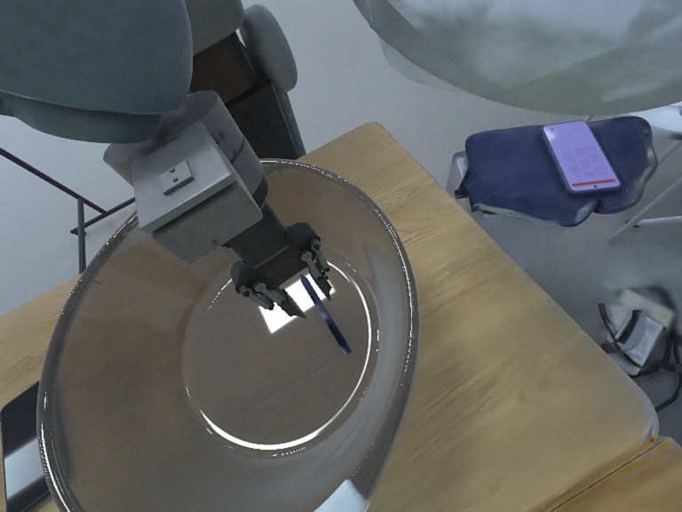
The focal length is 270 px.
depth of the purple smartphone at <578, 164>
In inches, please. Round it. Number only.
19

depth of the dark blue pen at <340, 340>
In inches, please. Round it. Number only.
14

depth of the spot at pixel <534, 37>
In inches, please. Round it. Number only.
4

